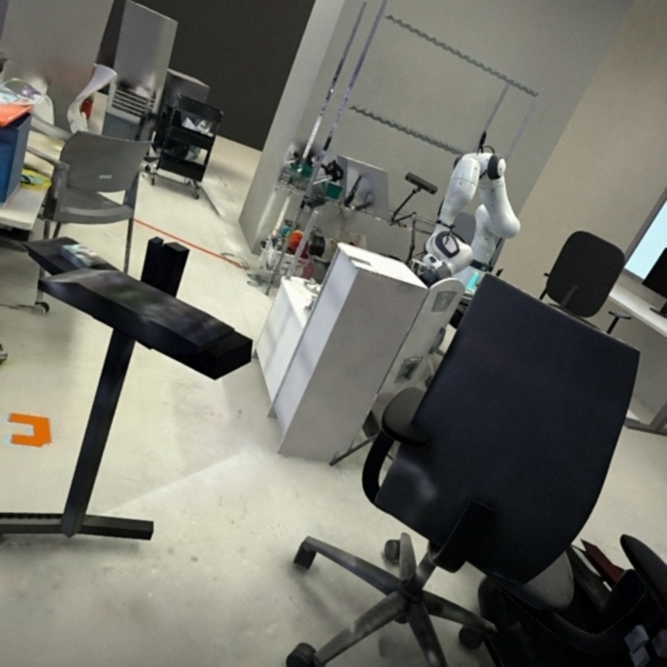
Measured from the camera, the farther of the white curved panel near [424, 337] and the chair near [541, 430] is the white curved panel.
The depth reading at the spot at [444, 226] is 2.47 m.
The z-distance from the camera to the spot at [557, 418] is 1.27 m.
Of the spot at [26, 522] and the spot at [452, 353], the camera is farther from the spot at [26, 522].
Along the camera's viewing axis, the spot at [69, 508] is 1.57 m out.
